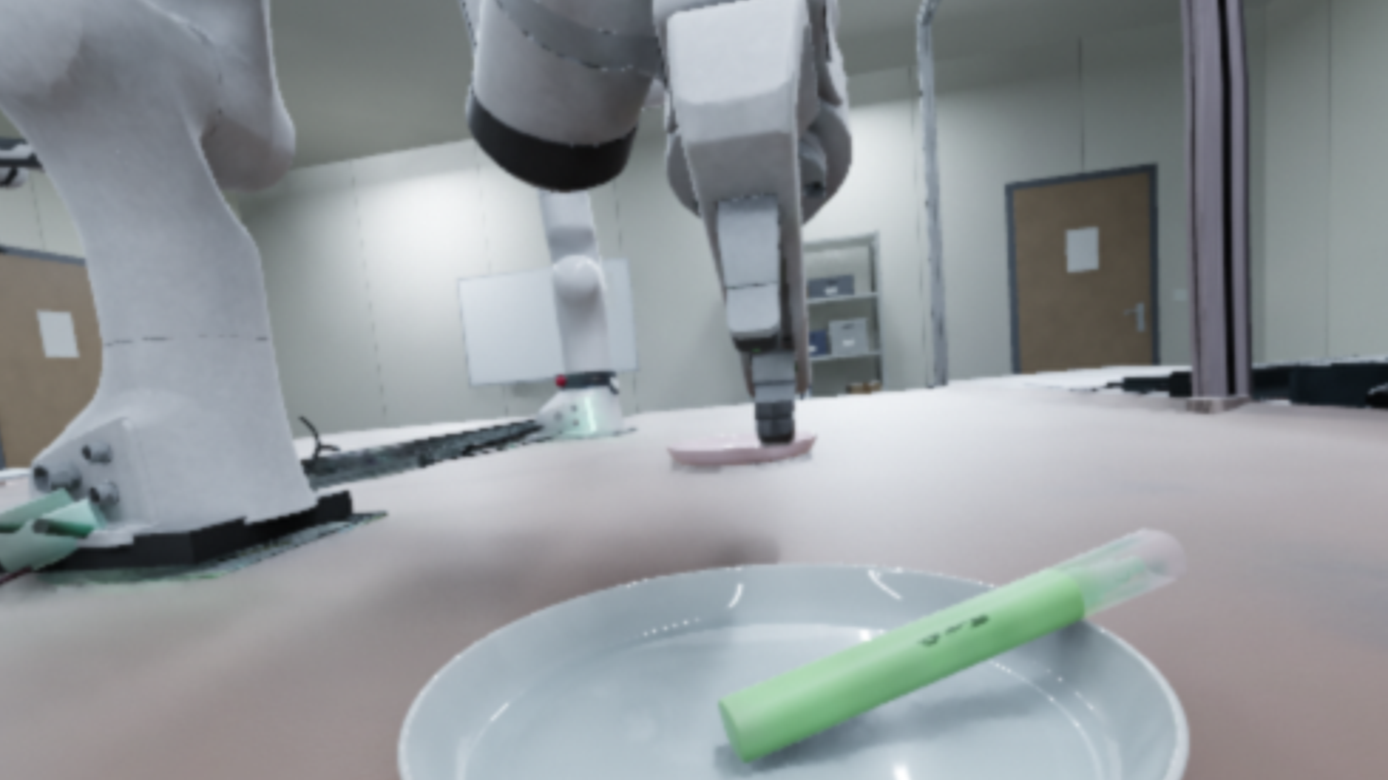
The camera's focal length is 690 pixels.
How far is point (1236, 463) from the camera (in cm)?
51.9
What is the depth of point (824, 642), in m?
0.238
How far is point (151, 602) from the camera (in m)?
0.400
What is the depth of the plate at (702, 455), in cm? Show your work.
Real size ~ 16.2 cm
Edges: (669, 452), (811, 446)
Apparent size = sqrt((811 - 669)**2 + (452 - 446)**2) = 142 px
Depth = focal length * real size / apparent size = 690 * 16.2 / 142 = 78.7 cm
